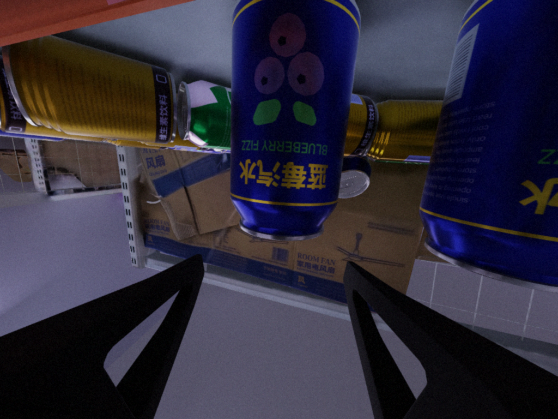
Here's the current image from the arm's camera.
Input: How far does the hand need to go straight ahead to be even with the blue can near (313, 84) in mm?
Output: 10 millimetres
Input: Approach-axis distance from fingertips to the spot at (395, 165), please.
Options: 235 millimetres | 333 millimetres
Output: 235 millimetres
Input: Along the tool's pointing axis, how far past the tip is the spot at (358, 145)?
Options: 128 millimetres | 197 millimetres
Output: 128 millimetres
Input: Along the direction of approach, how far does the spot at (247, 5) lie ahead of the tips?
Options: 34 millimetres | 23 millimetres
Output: 23 millimetres
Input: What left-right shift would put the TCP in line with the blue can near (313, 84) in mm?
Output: Right: 17 millimetres
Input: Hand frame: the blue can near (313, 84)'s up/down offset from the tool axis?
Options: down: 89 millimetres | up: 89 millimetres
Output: up: 89 millimetres
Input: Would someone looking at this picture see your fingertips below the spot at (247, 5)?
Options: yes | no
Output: yes
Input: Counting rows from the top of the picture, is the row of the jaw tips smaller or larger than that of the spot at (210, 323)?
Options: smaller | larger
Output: smaller
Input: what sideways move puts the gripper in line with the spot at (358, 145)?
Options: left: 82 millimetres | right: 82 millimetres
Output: right: 82 millimetres
